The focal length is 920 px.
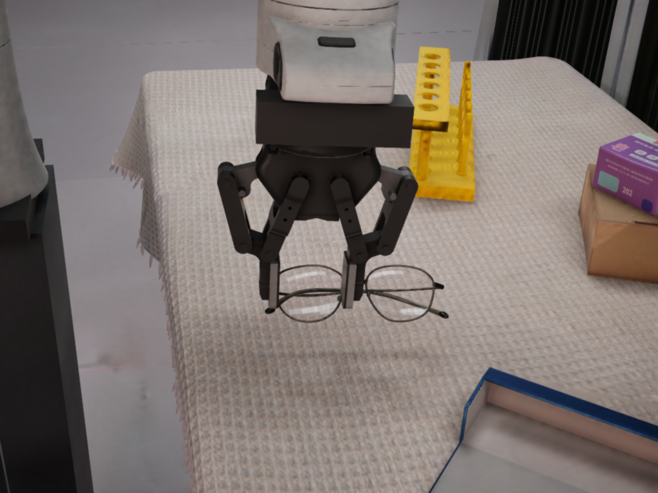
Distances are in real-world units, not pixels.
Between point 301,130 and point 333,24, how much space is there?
66 mm

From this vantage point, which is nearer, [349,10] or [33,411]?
[349,10]

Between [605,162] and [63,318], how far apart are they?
0.563 m

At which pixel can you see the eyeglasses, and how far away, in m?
(405, 297), 0.674 m

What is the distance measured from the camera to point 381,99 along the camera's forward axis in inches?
20.31

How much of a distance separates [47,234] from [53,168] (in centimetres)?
10.3

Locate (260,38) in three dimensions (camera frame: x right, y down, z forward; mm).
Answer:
(-42, -128, 567)

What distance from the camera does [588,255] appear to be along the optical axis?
0.807 meters

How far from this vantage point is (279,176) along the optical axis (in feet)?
2.000

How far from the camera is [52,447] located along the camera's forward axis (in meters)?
0.958

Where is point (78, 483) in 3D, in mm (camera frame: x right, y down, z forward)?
(-277, 262, 1018)

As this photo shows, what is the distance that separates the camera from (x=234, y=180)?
0.607m

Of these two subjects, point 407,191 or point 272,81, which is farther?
point 407,191

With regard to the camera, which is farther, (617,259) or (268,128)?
(617,259)

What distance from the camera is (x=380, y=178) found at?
2.047ft

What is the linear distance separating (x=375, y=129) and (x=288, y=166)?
0.307ft

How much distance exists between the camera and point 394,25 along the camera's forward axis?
55.8cm

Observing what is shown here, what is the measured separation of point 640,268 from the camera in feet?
2.594

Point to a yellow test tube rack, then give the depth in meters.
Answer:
(445, 174), 0.929 meters
